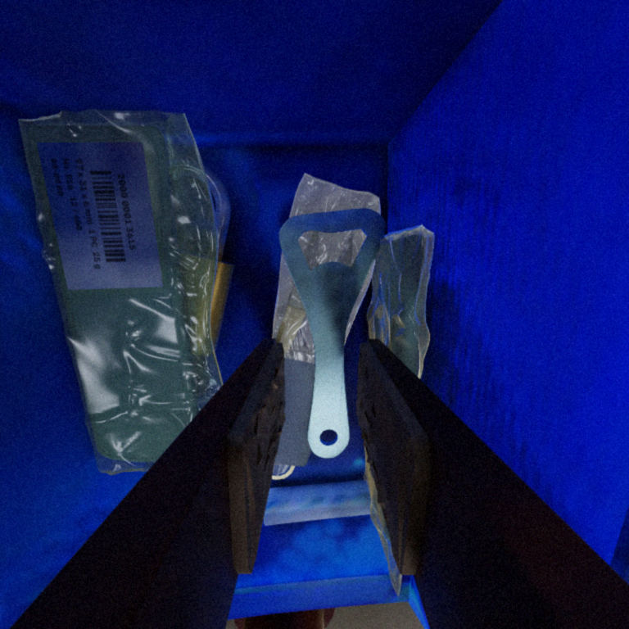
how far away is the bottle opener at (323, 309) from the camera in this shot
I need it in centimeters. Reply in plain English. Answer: The bottle opener at (323, 309) has a depth from the camera of 8.4 centimeters.
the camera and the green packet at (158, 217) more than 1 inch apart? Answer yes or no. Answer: yes
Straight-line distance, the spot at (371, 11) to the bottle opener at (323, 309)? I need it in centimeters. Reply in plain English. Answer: The estimated distance from the bottle opener at (323, 309) to the spot at (371, 11) is 6.4 centimeters.
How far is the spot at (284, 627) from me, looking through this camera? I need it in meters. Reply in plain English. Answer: The camera sees the spot at (284, 627) at a depth of 0.281 meters.
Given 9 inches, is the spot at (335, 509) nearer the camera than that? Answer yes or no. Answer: yes
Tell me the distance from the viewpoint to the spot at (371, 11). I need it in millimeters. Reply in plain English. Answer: The z-distance from the camera to the spot at (371, 11) is 40 millimeters.
